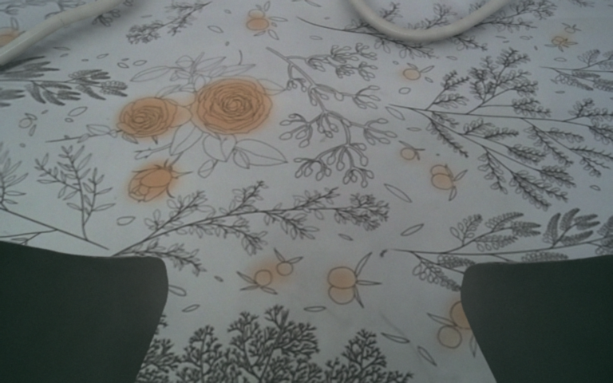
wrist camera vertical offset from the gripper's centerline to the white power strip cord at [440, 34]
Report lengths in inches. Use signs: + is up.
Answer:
1.0
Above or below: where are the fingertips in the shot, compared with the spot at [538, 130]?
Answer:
below
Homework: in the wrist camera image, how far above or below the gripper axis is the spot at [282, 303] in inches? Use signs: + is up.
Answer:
-1.8
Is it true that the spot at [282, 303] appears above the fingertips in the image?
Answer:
no
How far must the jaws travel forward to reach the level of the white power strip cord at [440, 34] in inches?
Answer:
6.5
